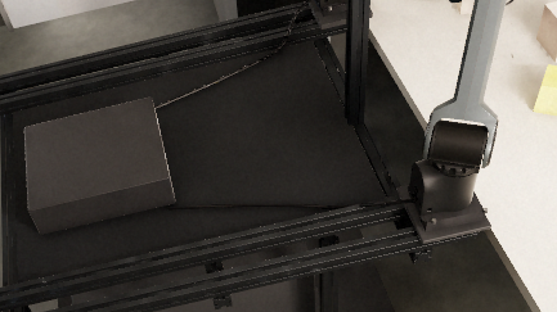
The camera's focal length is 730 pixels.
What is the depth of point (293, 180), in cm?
132.9
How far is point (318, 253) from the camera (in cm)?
119.4
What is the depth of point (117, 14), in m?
3.035
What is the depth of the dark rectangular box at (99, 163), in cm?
134.6
